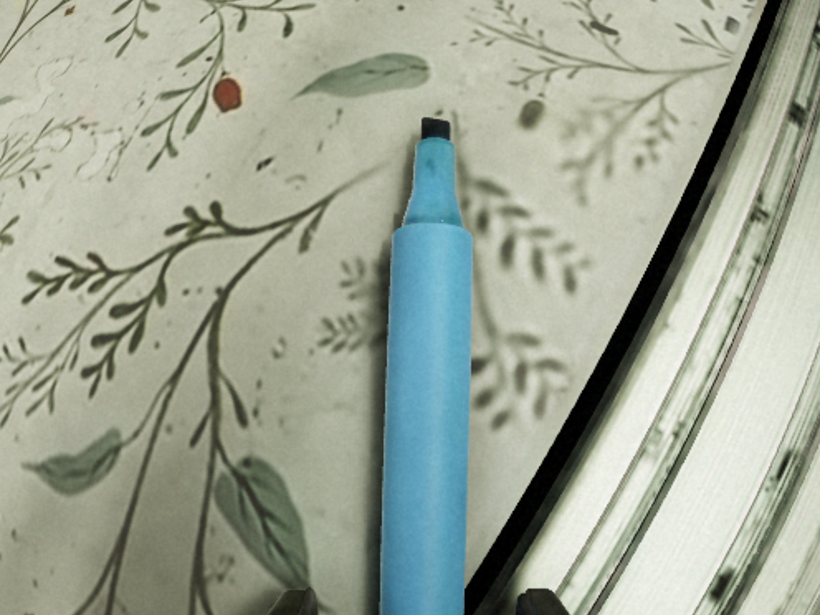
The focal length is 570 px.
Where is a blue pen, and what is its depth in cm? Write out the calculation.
Position in the image: (442, 343)
Opposite edges: (383, 436), (469, 438)
Span in pixels = √((469 − 383)² + (438 − 436)²) = 86 px
Real span ≈ 1.5 cm
Distance = focal length × real span / span in pixels = 570 × 1.5 / 86 = 9.9 cm
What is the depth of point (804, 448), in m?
0.114
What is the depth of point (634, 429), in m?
0.111
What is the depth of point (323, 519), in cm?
10.8
